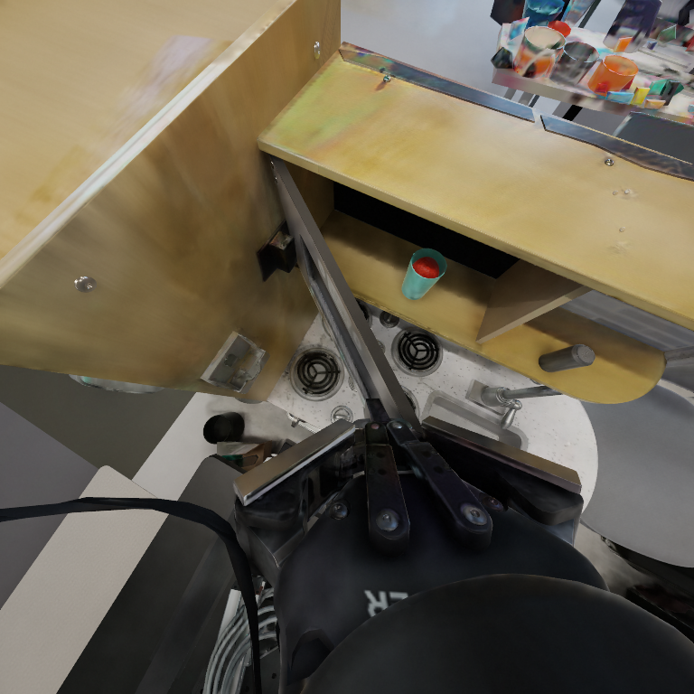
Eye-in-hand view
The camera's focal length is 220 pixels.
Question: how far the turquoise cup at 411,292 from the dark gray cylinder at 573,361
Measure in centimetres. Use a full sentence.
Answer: The turquoise cup at 411,292 and the dark gray cylinder at 573,361 sit about 22.0 centimeters from each other.

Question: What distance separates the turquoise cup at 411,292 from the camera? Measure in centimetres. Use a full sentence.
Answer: The distance from the camera to the turquoise cup at 411,292 is 33.2 centimeters.

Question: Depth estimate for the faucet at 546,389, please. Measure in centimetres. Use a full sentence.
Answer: The camera sees the faucet at 546,389 at a depth of 39.4 centimeters.

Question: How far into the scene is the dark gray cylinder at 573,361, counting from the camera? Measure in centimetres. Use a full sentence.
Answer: The camera sees the dark gray cylinder at 573,361 at a depth of 28.3 centimeters.

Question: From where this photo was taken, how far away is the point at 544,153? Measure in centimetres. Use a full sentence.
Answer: From where the picture was taken, the point at 544,153 is about 20.3 centimeters away.

